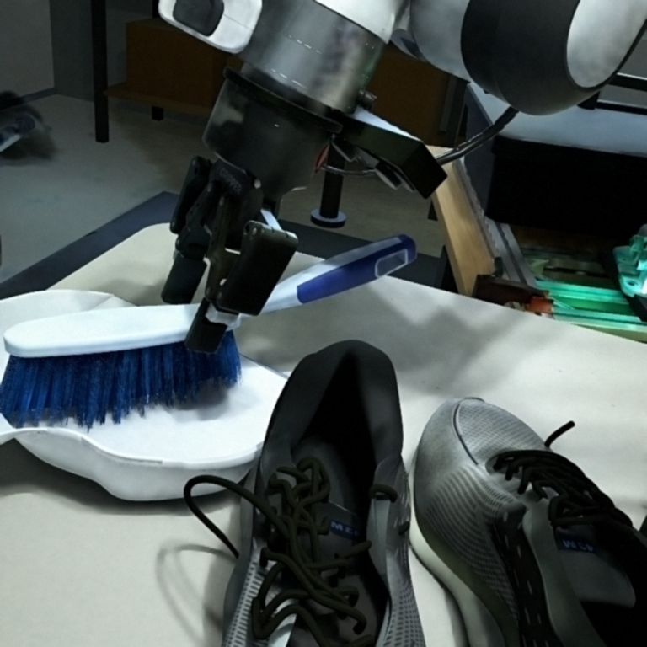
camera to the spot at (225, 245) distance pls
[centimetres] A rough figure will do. 46 cm.
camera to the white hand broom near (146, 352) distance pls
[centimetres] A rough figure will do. 48 cm.
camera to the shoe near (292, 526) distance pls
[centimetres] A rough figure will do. 30 cm.
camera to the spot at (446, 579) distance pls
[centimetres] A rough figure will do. 40 cm.
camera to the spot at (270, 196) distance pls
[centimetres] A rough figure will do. 44 cm.
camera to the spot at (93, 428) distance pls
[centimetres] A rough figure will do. 48 cm.
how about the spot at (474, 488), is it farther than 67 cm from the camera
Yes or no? No.
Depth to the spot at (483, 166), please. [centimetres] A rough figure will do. 124 cm.
